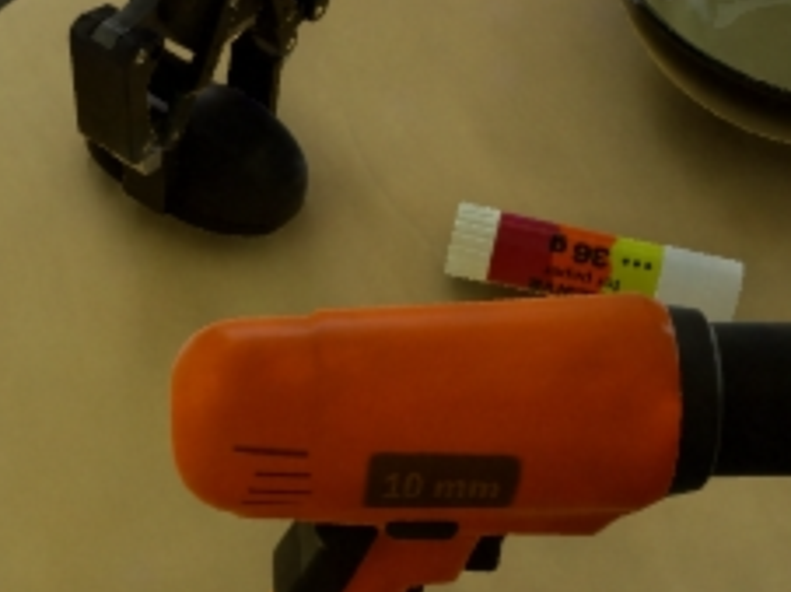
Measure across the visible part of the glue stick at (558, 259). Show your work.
Actual span ≈ 8.2 cm
Edges: (451, 237), (657, 281)
Span in the image = √((657 − 451)² + (281 − 237)²) = 211 px
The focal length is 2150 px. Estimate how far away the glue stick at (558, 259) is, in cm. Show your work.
Depth = focal length × actual span / span in the image = 2150 × 8.2 / 211 = 83.6 cm
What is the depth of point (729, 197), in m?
0.904
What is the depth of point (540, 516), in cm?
56.6
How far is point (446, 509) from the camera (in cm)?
55.5
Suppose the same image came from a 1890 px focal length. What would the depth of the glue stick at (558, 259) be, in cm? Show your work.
Depth = focal length × actual span / span in the image = 1890 × 8.2 / 211 = 73.5 cm
